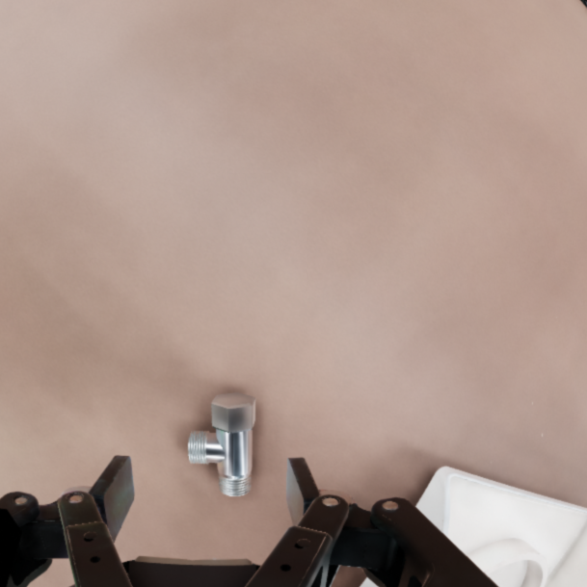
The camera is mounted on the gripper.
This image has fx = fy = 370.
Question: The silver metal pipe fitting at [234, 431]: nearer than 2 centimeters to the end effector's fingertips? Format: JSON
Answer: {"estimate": false}

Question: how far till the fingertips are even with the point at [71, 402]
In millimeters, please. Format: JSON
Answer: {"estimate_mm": 61}

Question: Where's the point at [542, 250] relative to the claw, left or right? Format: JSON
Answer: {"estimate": "right"}

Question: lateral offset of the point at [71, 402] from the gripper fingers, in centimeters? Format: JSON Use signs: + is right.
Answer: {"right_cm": -9.1}

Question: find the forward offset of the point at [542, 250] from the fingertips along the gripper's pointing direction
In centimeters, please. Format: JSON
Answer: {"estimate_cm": 6.4}

